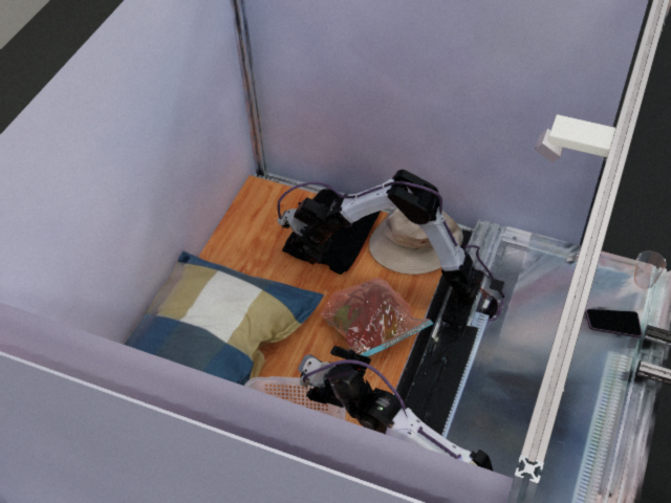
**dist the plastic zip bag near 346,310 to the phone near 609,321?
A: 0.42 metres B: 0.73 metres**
B

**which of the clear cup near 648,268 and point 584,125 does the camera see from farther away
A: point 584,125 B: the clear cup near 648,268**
B

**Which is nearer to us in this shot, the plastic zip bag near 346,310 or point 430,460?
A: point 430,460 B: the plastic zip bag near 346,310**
A

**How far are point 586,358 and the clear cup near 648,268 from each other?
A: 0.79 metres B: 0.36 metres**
B

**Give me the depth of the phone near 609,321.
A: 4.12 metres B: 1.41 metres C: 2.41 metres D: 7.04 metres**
C

